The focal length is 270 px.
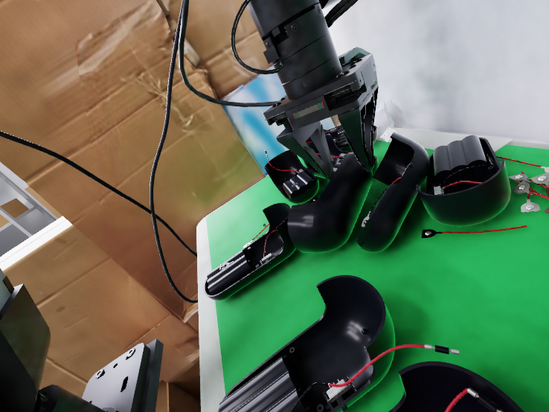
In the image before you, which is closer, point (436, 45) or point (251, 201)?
point (436, 45)

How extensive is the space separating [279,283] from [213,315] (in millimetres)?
87

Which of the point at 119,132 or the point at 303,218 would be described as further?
the point at 119,132

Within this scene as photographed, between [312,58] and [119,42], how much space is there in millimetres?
378

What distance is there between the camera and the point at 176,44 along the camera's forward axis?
36.5cm

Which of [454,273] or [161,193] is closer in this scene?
[454,273]

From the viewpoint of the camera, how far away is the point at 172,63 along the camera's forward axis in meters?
0.37

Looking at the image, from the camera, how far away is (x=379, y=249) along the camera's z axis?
0.24m

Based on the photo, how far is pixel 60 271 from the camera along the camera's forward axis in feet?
2.09

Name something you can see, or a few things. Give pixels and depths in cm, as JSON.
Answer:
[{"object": "black power cable", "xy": [114, 190], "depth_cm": 34.6}, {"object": "black curved shell", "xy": [330, 212], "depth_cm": 25.9}]

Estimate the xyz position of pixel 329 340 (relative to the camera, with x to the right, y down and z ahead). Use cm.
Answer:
(4.1, 10.2, 19.7)

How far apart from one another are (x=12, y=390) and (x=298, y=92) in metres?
0.29

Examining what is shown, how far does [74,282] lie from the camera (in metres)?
0.65

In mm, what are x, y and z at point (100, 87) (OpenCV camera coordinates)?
(-285, -191, 478)

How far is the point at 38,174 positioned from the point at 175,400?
0.67 m

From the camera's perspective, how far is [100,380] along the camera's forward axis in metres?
0.27

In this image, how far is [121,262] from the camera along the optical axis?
589mm

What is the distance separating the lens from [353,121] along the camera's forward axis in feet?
0.81
